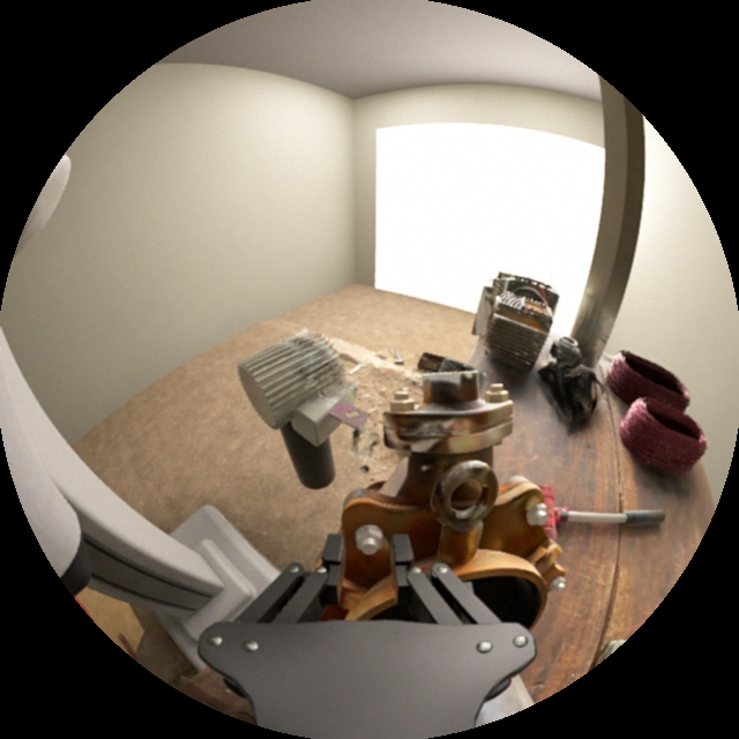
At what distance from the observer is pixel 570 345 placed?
50.7 cm

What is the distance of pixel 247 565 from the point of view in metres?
0.59

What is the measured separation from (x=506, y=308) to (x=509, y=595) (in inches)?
20.01

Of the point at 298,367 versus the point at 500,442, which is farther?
the point at 298,367

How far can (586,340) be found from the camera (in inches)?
20.72

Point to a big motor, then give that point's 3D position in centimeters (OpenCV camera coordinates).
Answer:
(314,408), at (-16.8, 11.9, 77.1)

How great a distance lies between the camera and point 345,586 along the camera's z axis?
0.338 ft

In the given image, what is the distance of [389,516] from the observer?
0.12 metres

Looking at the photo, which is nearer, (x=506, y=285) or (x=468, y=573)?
(x=468, y=573)

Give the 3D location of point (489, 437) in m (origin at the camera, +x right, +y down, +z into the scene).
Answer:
(0.060, 0.034, 0.117)

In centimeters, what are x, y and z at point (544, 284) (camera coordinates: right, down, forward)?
(50.0, -24.3, 59.1)

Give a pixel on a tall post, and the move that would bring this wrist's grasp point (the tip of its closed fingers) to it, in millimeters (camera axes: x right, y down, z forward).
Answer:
[612,251], offset (594, -373, 279)

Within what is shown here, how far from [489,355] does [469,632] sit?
595 millimetres

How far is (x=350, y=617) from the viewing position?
0.302ft

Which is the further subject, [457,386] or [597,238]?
[597,238]

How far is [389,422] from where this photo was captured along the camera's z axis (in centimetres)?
13.2

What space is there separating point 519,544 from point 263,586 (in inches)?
32.11

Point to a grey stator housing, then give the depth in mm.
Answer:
[512,333], 483 mm

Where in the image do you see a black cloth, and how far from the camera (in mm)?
(572, 395), 391 mm

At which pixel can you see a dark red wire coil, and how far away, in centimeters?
(652,426), 25.9 centimeters

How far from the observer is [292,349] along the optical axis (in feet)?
2.64

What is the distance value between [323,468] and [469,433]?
1077mm
